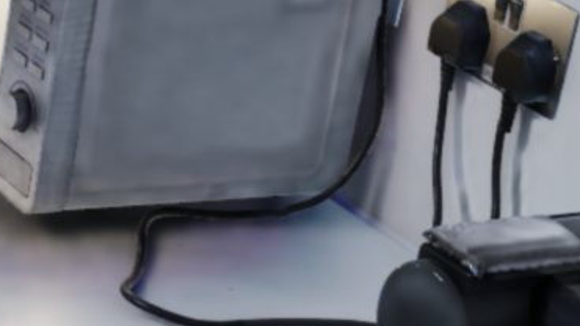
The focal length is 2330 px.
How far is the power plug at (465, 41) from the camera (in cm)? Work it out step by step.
Real size: about 5.0 cm
Endpoints: (431, 53), (490, 33)
Size in the image = sqrt((490 - 431)^2 + (53 - 33)^2) = 62 px
Distance from the camera = focal length * real size / size in the image = 2330 * 5.0 / 62 = 187.9 cm
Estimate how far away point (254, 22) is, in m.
1.806
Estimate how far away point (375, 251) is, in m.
1.880
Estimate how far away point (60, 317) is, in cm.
165.9
